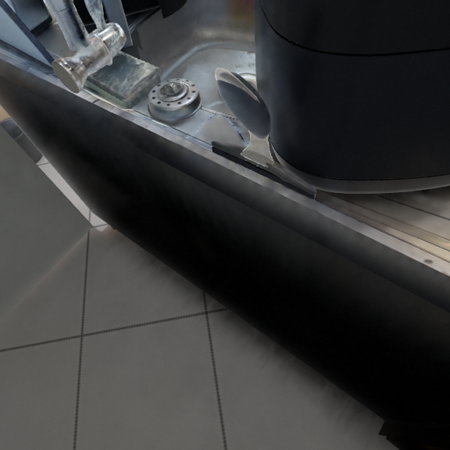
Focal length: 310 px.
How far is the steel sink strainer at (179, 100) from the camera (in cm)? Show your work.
Physical size ≈ 7.8 cm
Opposite edges: (148, 100), (202, 100)
Size in pixels = 202 - 148 = 54 px
Depth = focal length × physical size / size in pixels = 310 × 7.8 / 54 = 44.8 cm
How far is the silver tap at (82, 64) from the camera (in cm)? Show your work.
Physical size ≈ 6.7 cm
Opposite edges: (60, 80), (107, 47)
Size in pixels = √((107 - 60)² + (80 - 47)²) = 57 px
Depth = focal length × physical size / size in pixels = 310 × 6.7 / 57 = 36.4 cm
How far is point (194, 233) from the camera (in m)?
0.605
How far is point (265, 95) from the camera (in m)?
0.323
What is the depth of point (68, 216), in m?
1.258
